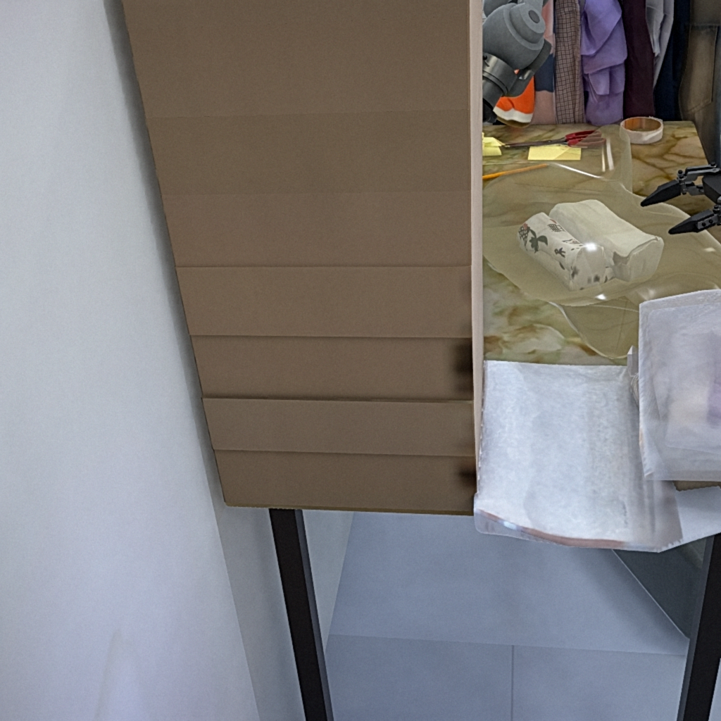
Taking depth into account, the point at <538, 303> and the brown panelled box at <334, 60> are 0.76 m apart.
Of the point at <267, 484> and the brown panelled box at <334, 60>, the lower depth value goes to the brown panelled box at <334, 60>.
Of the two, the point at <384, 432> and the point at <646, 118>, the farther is the point at <646, 118>.
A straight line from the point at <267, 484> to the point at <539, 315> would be 0.56 m long.
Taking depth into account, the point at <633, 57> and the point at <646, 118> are 0.13 m apart.
